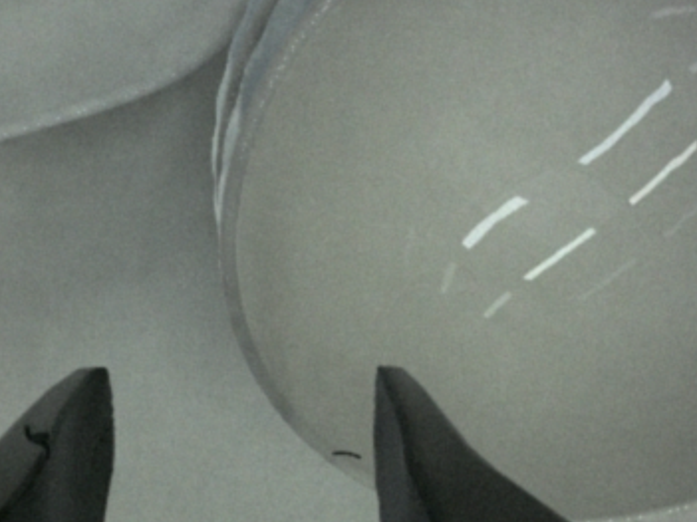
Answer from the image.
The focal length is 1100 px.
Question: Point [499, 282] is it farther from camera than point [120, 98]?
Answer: Yes.

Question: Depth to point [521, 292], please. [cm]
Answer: 22.0 centimetres.

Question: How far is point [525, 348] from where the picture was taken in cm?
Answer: 21.7 centimetres.

